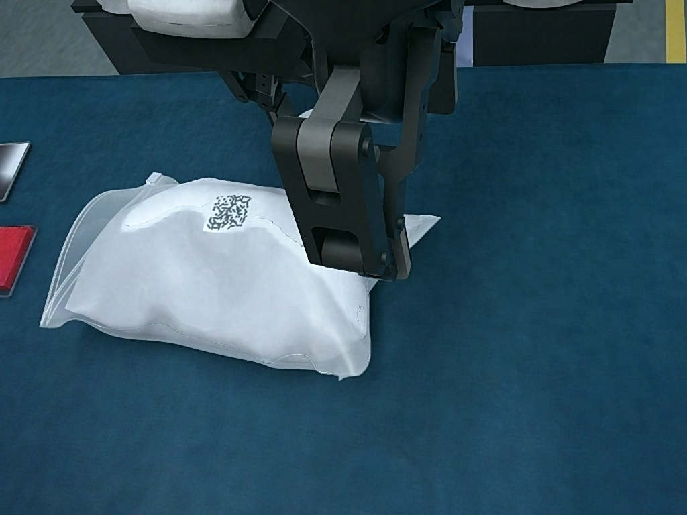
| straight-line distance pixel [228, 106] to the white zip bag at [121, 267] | 245 mm |
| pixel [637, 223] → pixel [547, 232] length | 67 mm |
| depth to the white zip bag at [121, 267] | 438 mm |
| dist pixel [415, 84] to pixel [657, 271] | 335 mm |
